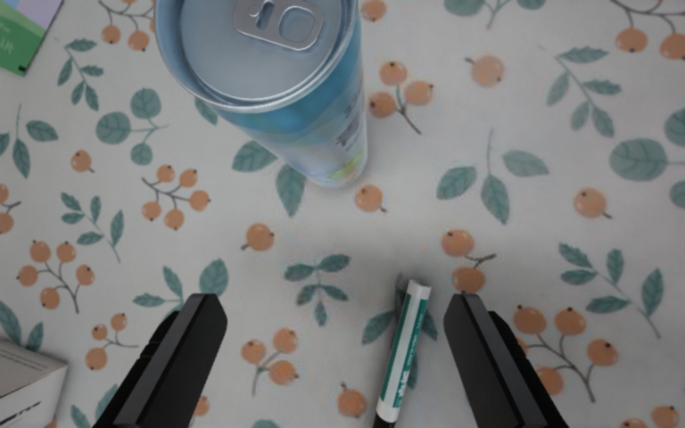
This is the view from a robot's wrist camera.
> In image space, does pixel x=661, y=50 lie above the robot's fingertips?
Yes.
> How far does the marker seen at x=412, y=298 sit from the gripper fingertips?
I'd put it at 106 mm.
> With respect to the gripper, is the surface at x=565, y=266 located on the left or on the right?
Looks like right.
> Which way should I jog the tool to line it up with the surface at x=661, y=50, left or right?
Right, judging by the image.
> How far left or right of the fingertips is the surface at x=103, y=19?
Just about 229 mm to the left.
